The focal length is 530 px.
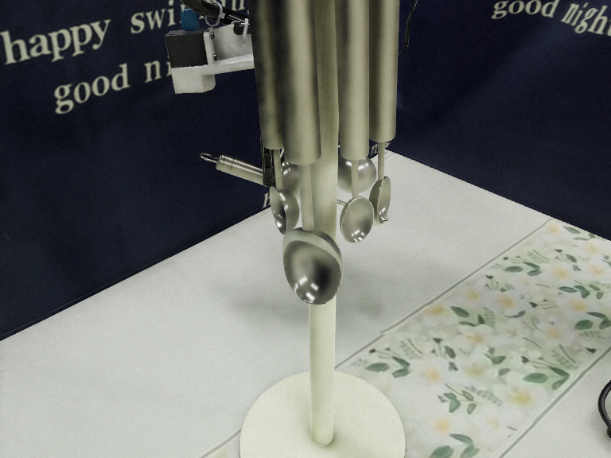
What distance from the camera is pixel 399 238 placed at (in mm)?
704

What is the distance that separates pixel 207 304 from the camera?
618mm

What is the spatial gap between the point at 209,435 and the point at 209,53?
0.327 m

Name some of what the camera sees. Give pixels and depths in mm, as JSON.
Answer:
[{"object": "steel scoop", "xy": [325, 264], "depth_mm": 340}, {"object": "steel kitchen utensil", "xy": [239, 168], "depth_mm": 463}, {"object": "hanging scoop", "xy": [350, 37], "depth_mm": 238}]

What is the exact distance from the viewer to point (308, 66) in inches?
9.77

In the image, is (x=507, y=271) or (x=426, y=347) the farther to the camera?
(x=507, y=271)

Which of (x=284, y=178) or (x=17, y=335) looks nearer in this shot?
(x=284, y=178)

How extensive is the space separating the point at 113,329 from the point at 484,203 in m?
0.520

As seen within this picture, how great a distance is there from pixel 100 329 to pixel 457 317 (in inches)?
15.49

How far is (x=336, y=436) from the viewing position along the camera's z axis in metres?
0.468

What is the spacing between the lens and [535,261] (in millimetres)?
652

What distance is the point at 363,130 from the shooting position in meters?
0.266

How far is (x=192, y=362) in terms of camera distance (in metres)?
0.549

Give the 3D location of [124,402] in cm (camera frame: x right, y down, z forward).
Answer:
(-17.3, 16.6, 51.2)

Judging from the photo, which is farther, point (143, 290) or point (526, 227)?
point (526, 227)

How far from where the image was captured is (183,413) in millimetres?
498

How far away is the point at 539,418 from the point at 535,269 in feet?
0.705

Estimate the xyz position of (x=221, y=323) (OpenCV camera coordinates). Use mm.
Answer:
(-93, 104, 592)
